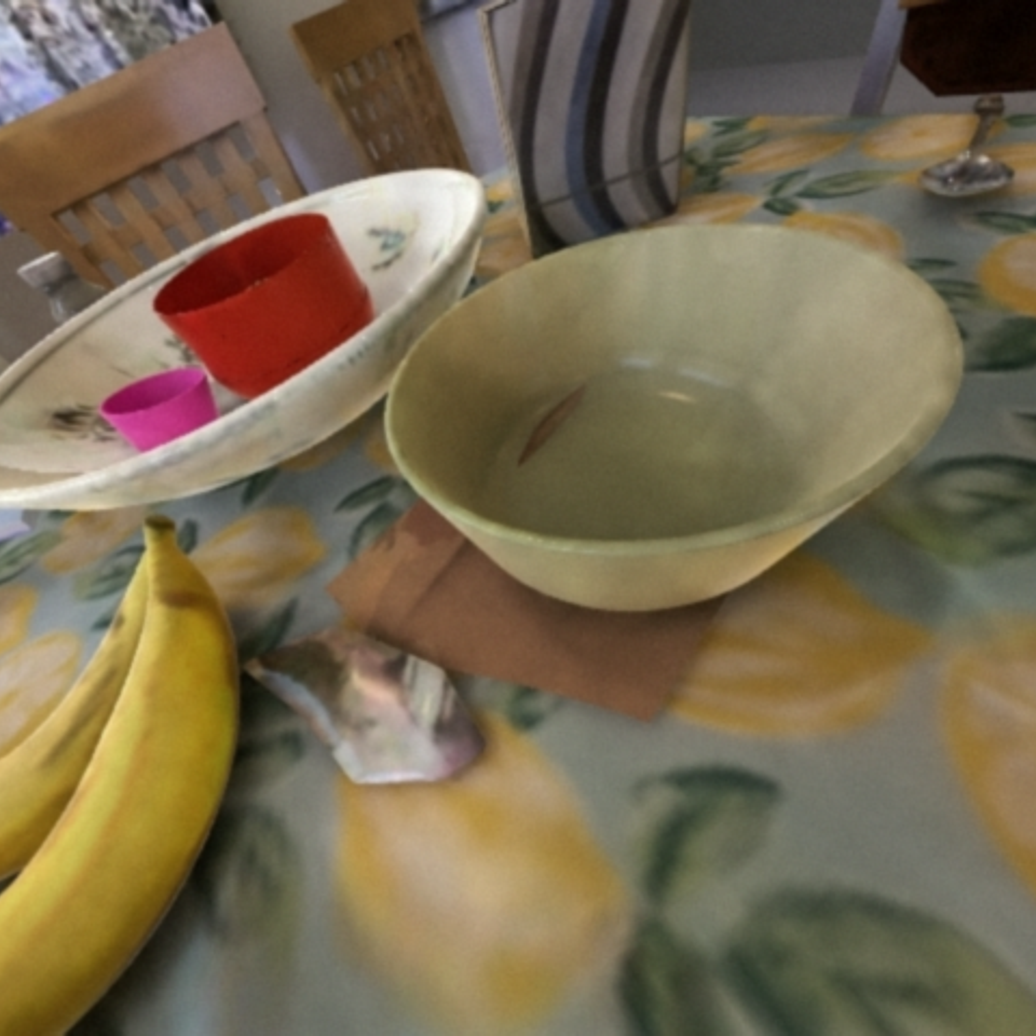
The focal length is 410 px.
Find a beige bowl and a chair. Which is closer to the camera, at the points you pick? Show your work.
Beige bowl: at (795, 421), depth: about 14.0 cm
Chair: at (156, 98), depth: about 58.1 cm
Comparison: 14.0 < 58.1
Closer: beige bowl
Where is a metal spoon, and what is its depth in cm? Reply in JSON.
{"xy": [963, 167], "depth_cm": 23.7}
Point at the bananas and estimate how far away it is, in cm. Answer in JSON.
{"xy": [89, 803], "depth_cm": 11.2}
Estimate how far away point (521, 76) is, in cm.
24.4
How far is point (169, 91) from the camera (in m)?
0.583
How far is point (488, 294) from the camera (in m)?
0.166
